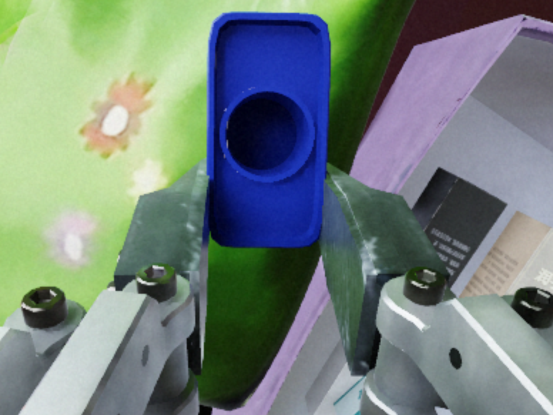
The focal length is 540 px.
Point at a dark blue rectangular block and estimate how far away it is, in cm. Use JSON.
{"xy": [251, 89], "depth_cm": 11.2}
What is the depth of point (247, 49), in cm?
11.2
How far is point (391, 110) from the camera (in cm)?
31.7
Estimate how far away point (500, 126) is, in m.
0.35
